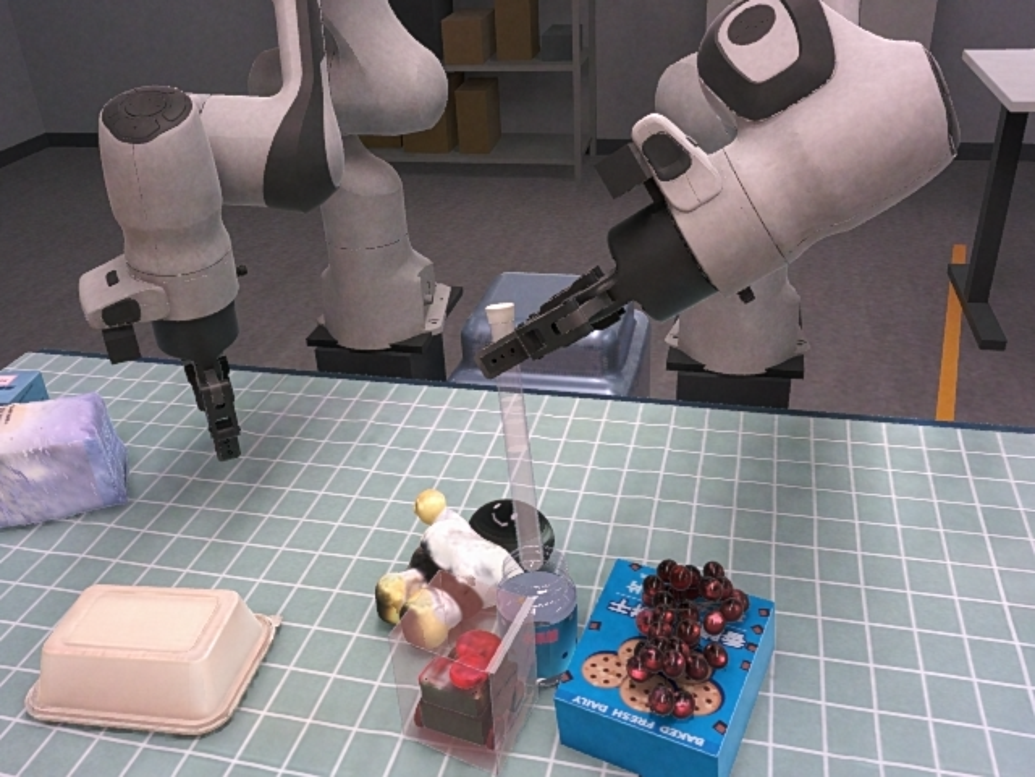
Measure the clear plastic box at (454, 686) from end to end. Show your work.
Real size: about 13.0 cm
Opposite edges: (429, 745), (497, 587)
Size in pixels = sqrt((497 - 429)^2 + (745 - 587)^2) = 172 px
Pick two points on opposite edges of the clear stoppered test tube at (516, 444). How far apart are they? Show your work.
Real size: about 15.9 cm
Opposite edges: (507, 370), (532, 571)
Size in pixels = sqrt((532 - 507)^2 + (571 - 370)^2) = 203 px
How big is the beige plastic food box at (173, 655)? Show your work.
Real size: about 16.3 cm
Opposite edges: (43, 643), (253, 663)
Size in pixels = sqrt((253 - 43)^2 + (663 - 643)^2) = 211 px
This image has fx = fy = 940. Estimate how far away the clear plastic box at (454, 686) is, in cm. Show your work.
Depth = focal length * real size / size in pixels = 940 * 13.0 / 172 = 71.0 cm
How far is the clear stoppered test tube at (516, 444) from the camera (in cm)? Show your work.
Depth = focal length * real size / size in pixels = 940 * 15.9 / 203 = 73.6 cm
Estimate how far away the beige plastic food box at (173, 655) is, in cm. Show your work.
Depth = focal length * real size / size in pixels = 940 * 16.3 / 211 = 72.6 cm
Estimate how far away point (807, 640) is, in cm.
79.1
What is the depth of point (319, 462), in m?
1.062
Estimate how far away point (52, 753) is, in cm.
72.7
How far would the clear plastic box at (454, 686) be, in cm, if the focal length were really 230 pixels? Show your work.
Depth = focal length * real size / size in pixels = 230 * 13.0 / 172 = 17.4 cm
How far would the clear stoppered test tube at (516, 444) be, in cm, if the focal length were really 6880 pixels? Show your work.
Depth = focal length * real size / size in pixels = 6880 * 15.9 / 203 = 538.9 cm
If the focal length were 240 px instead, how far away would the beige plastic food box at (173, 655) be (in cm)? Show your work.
Depth = focal length * real size / size in pixels = 240 * 16.3 / 211 = 18.5 cm
